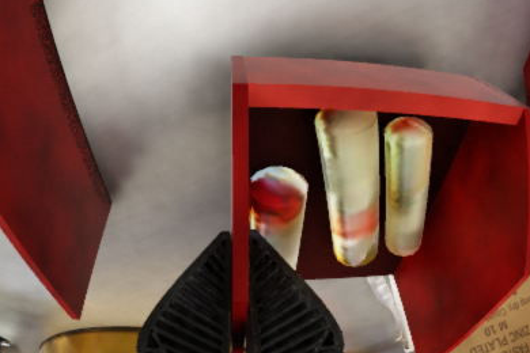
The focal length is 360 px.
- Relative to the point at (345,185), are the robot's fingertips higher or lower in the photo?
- lower
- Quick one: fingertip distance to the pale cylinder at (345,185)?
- 4.5 centimeters
